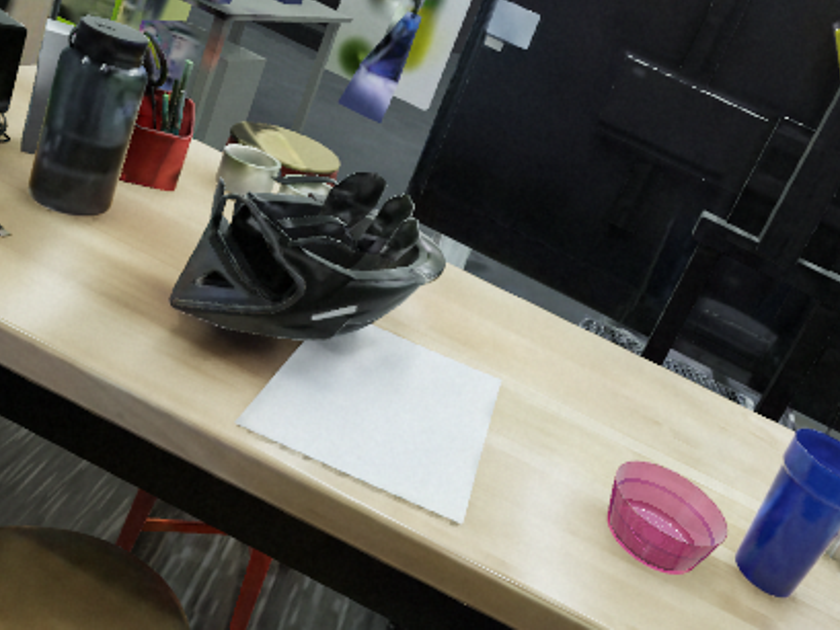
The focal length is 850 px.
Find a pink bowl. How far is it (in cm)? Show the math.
Location: (682, 516)
Edges: (616, 472), (704, 560)
Size in pixels = sqrt((704 - 616)^2 + (560 - 472)^2) = 124 px
True size ≈ 11.6 cm
Depth = focal length * true size / size in pixels = 850 * 11.6 / 124 = 79.5 cm
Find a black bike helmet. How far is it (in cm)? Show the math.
Location: (321, 249)
Edges: (302, 176), (309, 340)
Size in pixels = sqrt((309 - 302)^2 + (340 - 176)^2) = 164 px
True size ≈ 17.2 cm
Depth = focal length * true size / size in pixels = 850 * 17.2 / 164 = 89.1 cm
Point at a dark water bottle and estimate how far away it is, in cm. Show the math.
Location: (105, 109)
Edges: (61, 213), (116, 22)
Size in pixels = sqrt((116 - 61)^2 + (213 - 22)^2) = 199 px
True size ≈ 21.7 cm
Depth = focal length * true size / size in pixels = 850 * 21.7 / 199 = 92.7 cm
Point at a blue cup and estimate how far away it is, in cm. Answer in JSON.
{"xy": [822, 477], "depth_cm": 78.1}
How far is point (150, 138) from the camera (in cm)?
106.1
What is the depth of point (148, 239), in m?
0.97
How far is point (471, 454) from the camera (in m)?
0.83
